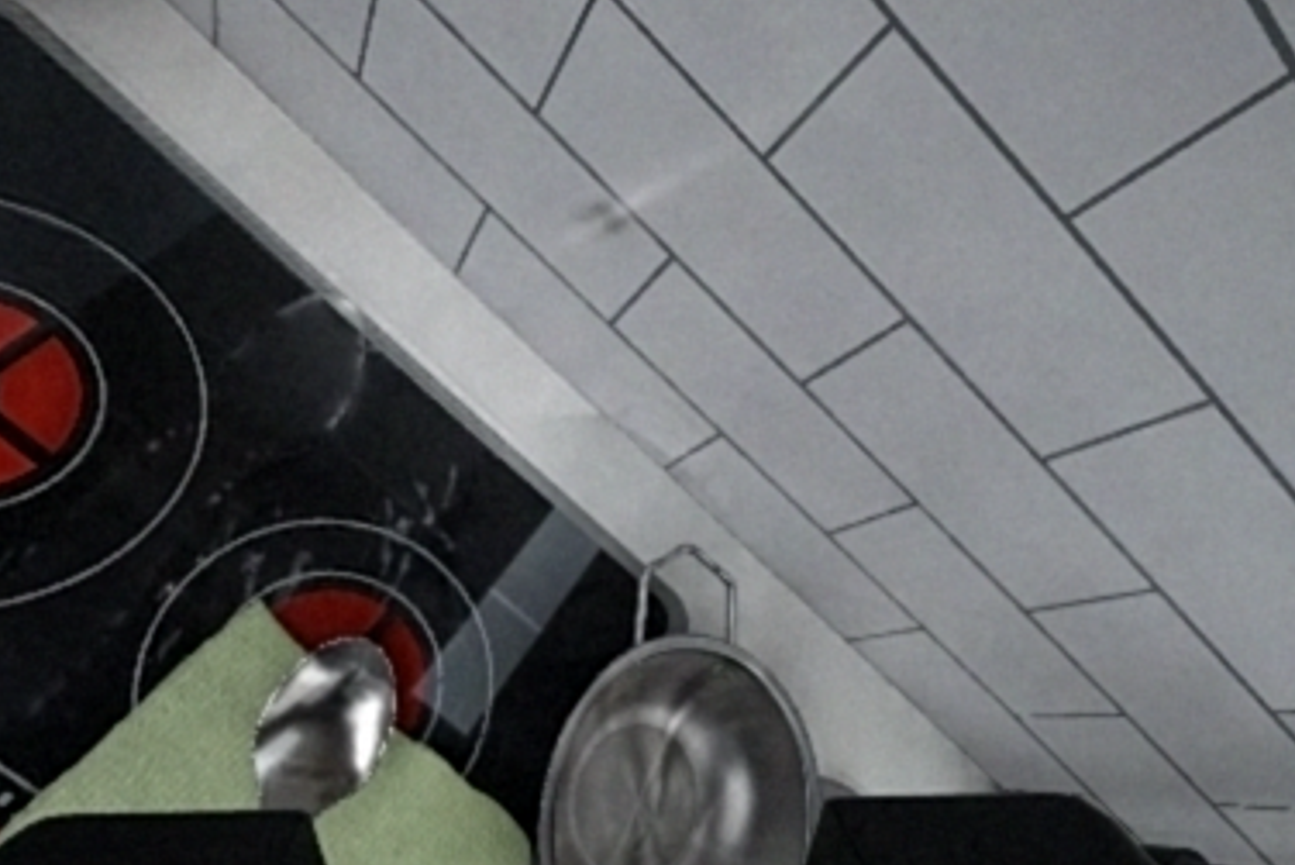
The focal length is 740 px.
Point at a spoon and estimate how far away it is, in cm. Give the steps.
Location: (335, 746)
Opposite edges: (268, 704), (382, 753)
Size in pixels = √((382 - 268)² + (753 - 704)²) = 124 px
Real size ≈ 3.1 cm
Distance = focal length × real size / size in pixels = 740 × 3.1 / 124 = 18.5 cm
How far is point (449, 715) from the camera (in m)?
0.210
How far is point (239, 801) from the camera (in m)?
0.179
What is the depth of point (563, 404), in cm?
25.7
